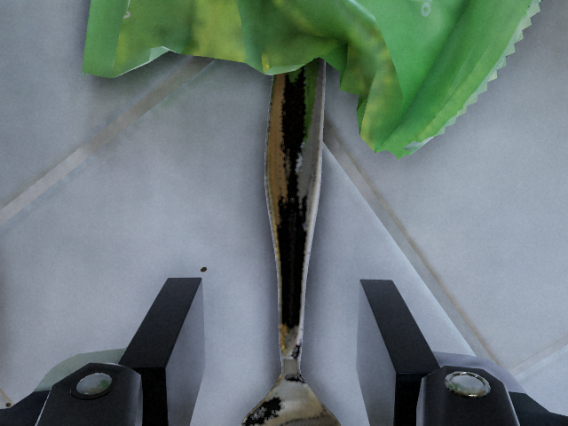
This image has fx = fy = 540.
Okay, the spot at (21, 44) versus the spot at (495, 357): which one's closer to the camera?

the spot at (21, 44)

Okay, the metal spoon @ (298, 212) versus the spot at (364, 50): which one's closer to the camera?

the spot at (364, 50)

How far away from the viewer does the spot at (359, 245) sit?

approximately 0.135 m

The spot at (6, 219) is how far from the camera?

approximately 0.134 m

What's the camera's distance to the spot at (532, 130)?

approximately 0.128 m

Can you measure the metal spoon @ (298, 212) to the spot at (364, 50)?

approximately 0.046 m

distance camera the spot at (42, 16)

approximately 0.121 m

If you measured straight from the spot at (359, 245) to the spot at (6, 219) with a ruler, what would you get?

approximately 0.088 m

